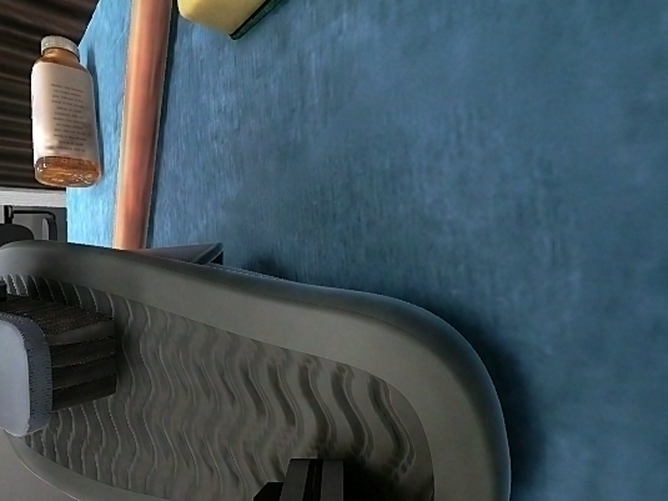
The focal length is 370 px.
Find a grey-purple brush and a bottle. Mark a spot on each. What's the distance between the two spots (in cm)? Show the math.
Grey-purple brush: at (29, 351), depth ≈ 11.2 cm
Bottle: at (61, 153), depth ≈ 40.9 cm
Offset in the image plane ≈ 25.7 cm
Depth offset = 40.9 − 11.2 = 29.7 cm
Straight-line distance = √(offset in the image plane² + depth offset²) = √(25.7² + 29.7²) = 39.3 cm
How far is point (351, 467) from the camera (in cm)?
9.5
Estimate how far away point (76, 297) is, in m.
0.15
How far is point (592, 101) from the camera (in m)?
0.09
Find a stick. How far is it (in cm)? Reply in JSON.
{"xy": [152, 44], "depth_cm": 26.2}
